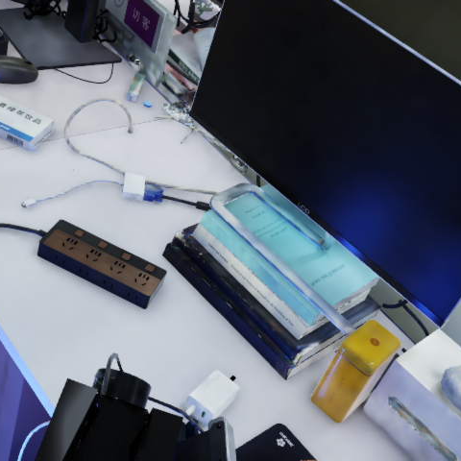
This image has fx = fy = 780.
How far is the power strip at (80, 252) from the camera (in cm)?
124.0
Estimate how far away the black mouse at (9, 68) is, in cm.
150.6
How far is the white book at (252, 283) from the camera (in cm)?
125.1
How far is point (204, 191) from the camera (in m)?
1.40
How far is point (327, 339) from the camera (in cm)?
117.0
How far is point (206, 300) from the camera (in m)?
1.23
